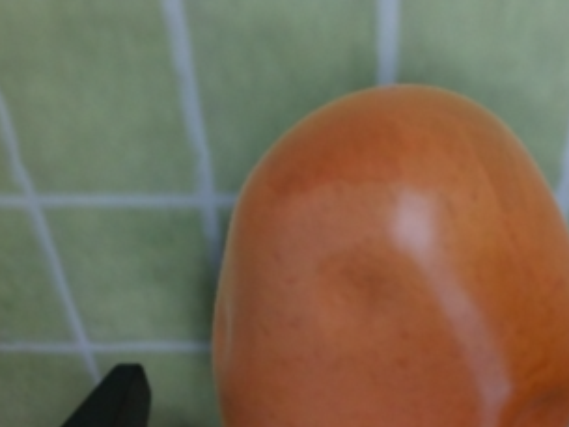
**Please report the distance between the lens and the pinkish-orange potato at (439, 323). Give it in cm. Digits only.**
8.5

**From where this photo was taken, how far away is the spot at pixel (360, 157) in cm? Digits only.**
8.9

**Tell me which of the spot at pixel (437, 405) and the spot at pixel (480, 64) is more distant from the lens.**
spot at pixel (480, 64)

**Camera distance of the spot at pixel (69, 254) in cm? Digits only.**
15.8

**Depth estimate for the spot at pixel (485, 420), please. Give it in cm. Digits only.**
9.0

